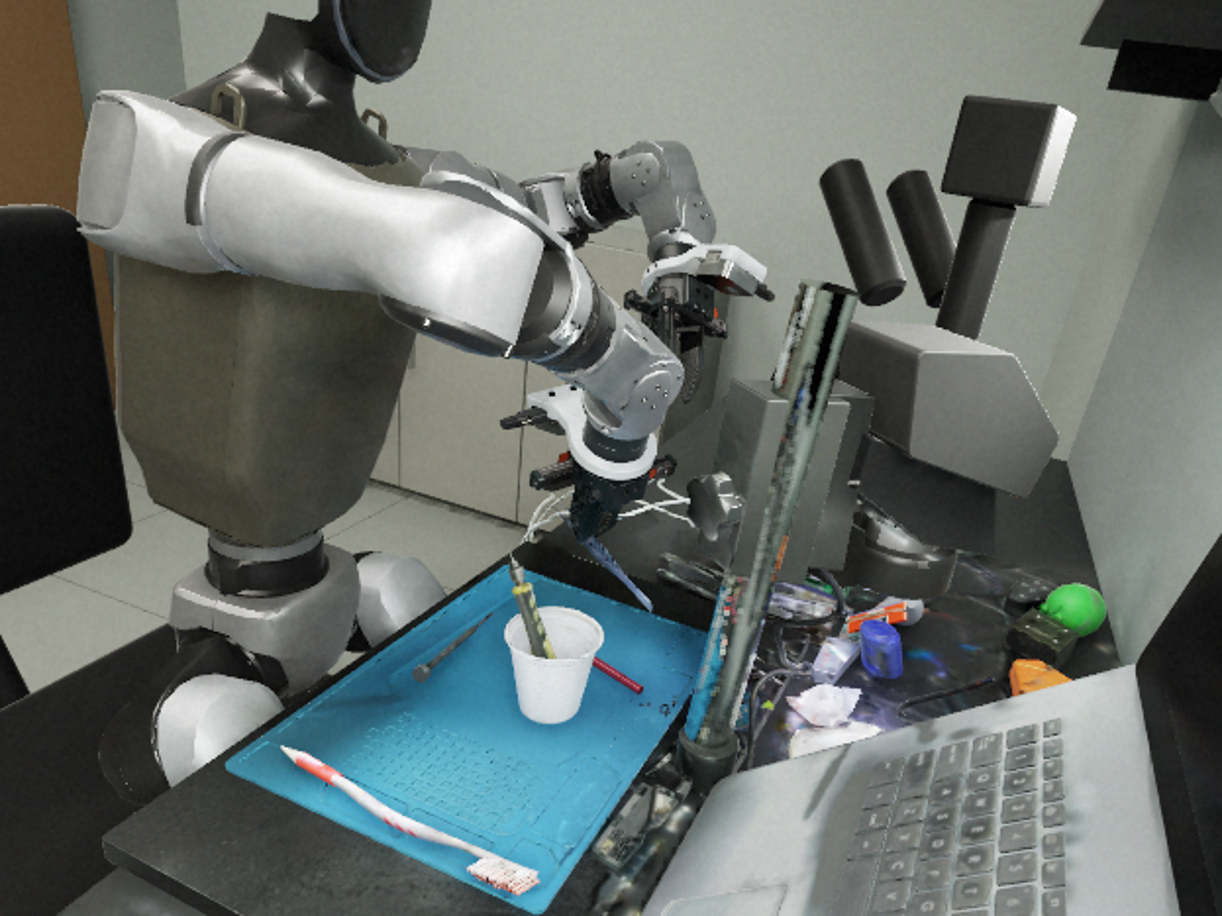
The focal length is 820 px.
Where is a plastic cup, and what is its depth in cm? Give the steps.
Location: (542, 703)
Edge pixels: (547, 606), (572, 717)
Span in the image = √((572 - 547)² + (717 - 606)²) = 114 px
Real span ≈ 8.3 cm
Distance = focal length · real span / span in the image = 820 · 8.3 / 114 = 59.7 cm
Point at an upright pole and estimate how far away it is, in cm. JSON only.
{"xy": [818, 310], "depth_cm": 43.6}
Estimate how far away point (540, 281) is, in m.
0.417
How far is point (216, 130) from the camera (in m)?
0.394
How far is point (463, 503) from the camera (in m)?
2.416
